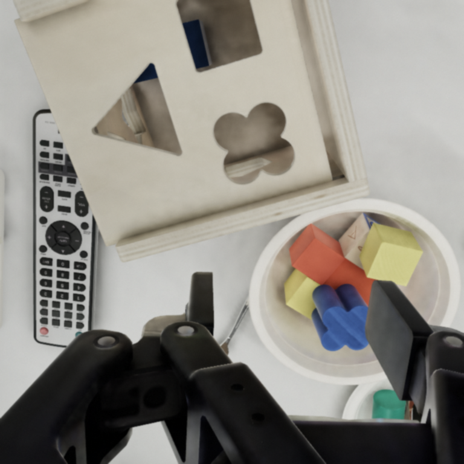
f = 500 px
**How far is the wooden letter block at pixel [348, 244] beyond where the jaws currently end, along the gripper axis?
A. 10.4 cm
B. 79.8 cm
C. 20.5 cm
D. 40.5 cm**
C.

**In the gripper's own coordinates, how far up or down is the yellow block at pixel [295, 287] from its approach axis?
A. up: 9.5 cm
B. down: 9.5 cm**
B.

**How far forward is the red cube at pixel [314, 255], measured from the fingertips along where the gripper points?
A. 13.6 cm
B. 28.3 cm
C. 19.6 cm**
C.

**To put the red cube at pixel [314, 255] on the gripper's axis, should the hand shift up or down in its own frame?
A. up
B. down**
B.

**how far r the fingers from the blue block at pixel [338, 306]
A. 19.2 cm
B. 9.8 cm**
A.

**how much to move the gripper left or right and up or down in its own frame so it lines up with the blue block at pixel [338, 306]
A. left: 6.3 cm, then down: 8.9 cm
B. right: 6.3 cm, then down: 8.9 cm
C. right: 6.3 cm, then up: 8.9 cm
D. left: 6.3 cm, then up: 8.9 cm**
B.

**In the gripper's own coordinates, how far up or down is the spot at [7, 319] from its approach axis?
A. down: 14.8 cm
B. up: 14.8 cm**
A.

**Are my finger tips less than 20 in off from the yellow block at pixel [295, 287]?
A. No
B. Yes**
B.

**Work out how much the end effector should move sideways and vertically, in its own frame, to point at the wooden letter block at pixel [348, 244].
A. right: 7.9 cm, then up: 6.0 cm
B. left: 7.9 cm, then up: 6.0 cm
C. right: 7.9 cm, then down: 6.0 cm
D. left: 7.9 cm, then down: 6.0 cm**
C.

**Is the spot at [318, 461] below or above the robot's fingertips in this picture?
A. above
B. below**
B.

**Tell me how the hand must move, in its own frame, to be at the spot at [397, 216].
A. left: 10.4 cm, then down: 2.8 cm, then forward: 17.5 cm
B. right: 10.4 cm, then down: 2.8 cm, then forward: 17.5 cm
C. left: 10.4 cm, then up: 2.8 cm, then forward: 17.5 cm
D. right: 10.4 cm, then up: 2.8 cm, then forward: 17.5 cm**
B.

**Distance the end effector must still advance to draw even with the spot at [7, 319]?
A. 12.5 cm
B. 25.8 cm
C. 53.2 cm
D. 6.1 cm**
B.

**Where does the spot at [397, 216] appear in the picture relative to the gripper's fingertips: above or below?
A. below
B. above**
B.

